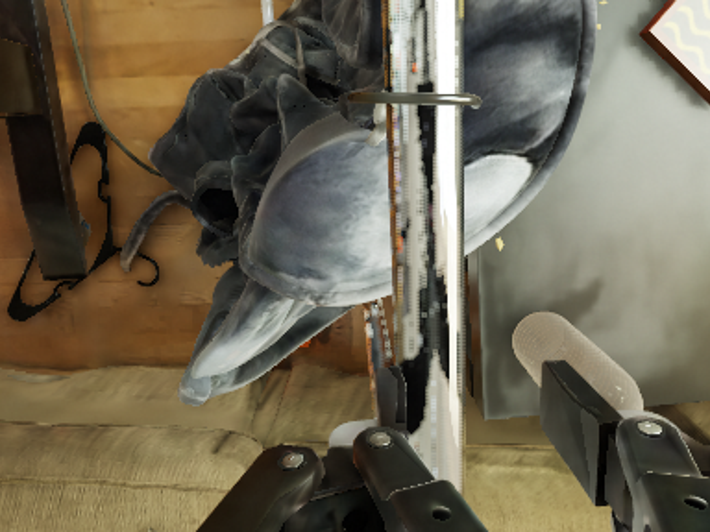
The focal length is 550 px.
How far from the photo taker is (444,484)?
9.4 centimetres

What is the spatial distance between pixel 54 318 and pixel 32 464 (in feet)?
1.510

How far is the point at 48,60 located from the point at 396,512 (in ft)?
3.092

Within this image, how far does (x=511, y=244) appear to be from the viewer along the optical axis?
0.570m

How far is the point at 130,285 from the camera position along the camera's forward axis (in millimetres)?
1032

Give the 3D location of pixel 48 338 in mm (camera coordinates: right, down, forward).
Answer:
(-591, 141, 1053)

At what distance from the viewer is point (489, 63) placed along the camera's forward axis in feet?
0.773

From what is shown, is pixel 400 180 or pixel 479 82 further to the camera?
pixel 479 82

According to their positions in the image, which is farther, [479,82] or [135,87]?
[135,87]

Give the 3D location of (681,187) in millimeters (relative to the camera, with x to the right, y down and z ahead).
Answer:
(328, -79, 559)

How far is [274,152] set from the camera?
777mm

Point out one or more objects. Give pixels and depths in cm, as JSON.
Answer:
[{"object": "hanger", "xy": [95, 139], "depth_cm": 96.7}]

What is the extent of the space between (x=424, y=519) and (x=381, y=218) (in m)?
0.166

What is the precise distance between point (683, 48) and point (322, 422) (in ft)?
2.120

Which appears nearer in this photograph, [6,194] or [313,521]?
[313,521]

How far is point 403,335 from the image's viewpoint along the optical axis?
6.06 inches

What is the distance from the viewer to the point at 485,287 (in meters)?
0.580

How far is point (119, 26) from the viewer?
933mm
